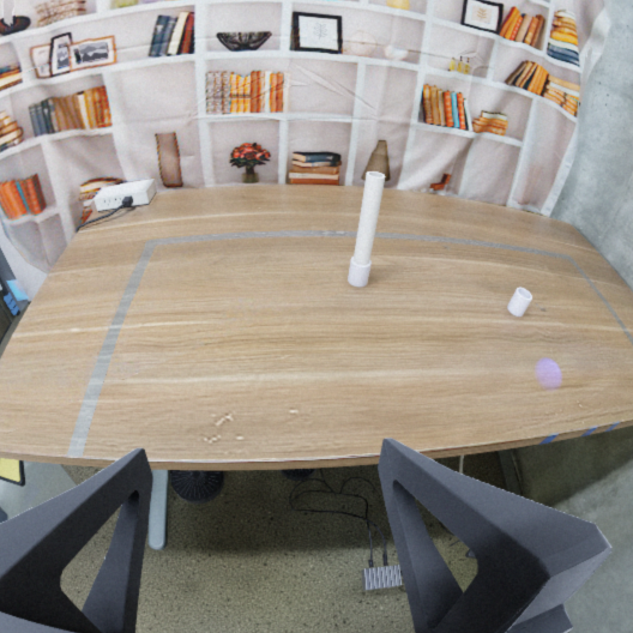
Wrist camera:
* **the pipe at <363, 254> camera range (m):** 0.545
* **depth to the white power strip at <119, 193> (m):** 0.753
* **range to the point at <247, 553> (m):** 0.962
* **the point at <348, 345> distance to camera (m):** 0.487
